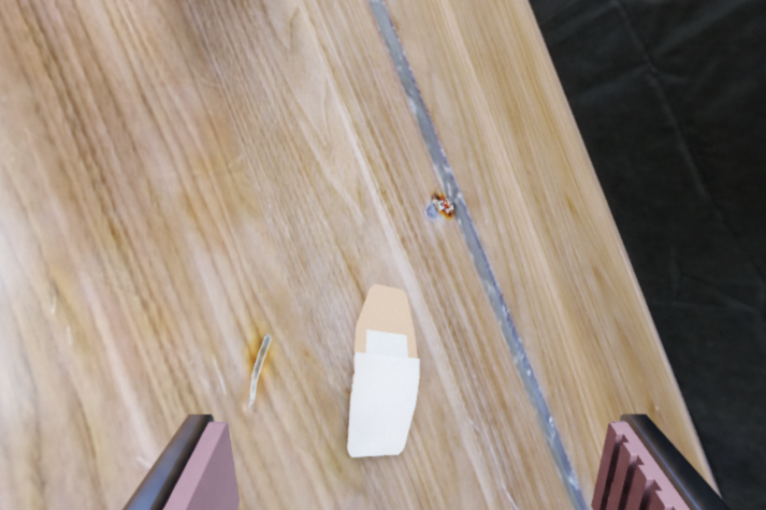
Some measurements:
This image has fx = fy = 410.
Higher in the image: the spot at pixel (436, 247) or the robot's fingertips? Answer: the spot at pixel (436, 247)
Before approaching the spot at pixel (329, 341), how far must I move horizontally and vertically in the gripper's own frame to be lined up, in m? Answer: left: 0.039 m, down: 0.085 m
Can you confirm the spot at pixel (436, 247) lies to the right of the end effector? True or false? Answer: true
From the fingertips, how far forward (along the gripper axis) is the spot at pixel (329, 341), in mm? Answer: about 151 mm
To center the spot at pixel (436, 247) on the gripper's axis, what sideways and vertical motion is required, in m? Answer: right: 0.035 m, down: 0.057 m
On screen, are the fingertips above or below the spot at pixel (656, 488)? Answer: above
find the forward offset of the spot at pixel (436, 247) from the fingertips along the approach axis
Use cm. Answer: about 23.5 cm
